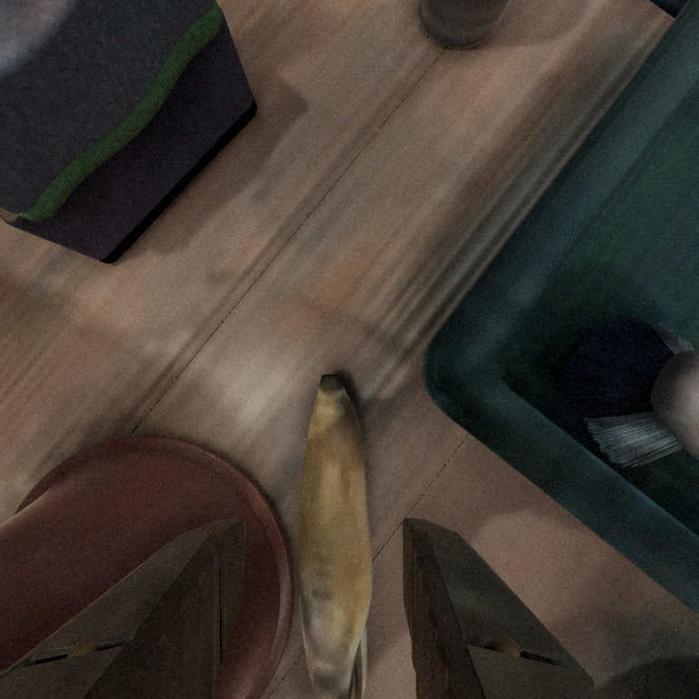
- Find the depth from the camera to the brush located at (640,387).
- Its depth is about 10.7 centimeters.
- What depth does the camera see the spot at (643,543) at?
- Roughly 6.6 centimeters from the viewpoint.
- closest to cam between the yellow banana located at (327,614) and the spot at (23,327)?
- It's the yellow banana located at (327,614).
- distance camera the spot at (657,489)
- Depth: 13.2 centimeters.
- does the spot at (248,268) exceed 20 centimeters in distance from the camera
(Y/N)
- N
